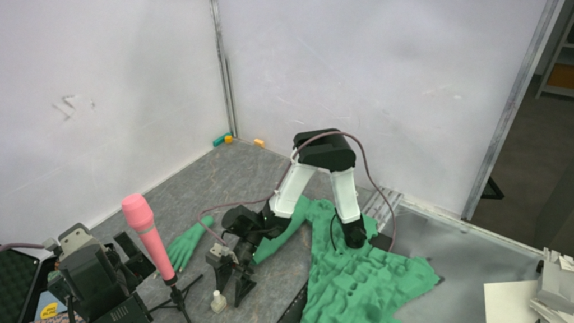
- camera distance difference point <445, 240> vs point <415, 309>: 173 millimetres.
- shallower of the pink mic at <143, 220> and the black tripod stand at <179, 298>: The pink mic.
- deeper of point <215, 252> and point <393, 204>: Point <393, 204>.
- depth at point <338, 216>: 917 millimetres.
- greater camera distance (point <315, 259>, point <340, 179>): Point <315, 259>.
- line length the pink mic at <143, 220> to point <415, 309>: 695 millimetres.
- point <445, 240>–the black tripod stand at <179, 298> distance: 790 millimetres.
